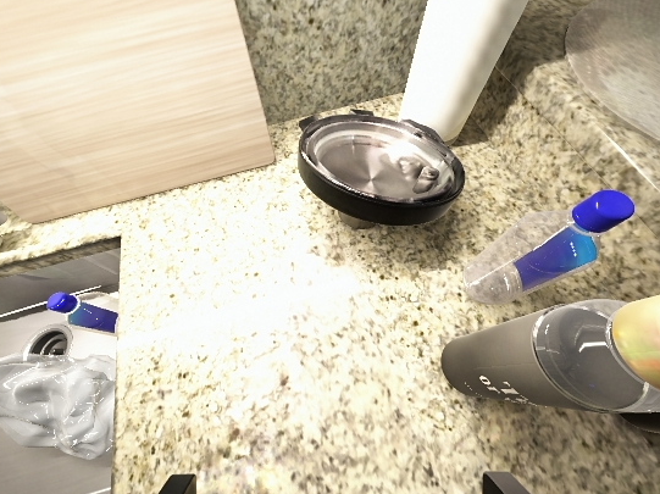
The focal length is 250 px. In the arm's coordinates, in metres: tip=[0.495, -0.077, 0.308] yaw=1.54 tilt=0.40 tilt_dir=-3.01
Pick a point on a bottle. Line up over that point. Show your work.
Bottle: pixel (578, 337)
Going straight down, the gripper lands at: (333, 404)
Gap right in the image ≈ 0.145 m
Gap up in the image ≈ 0.053 m
Image right, in the arm's axes = (cos(yaw), sin(yaw)) = (cos(1.54), sin(1.54)) = (0.031, 1.000)
Image up, in the arm's axes = (-sin(yaw), cos(yaw)) = (-1.000, 0.031)
Move = gap right * image right + gap up * image up = 0.145 * (0.031, 1.000) + 0.053 * (-1.000, 0.031) = (-0.049, 0.147) m
New position = tip + move = (0.495, -0.077) + (-0.049, 0.147) = (0.446, 0.070) m
Length of the move = sqrt((-0.049)^2 + 0.147^2) = 0.155 m
Lined up before the move (within 0.02 m)? 0.155 >= 0.02, so no
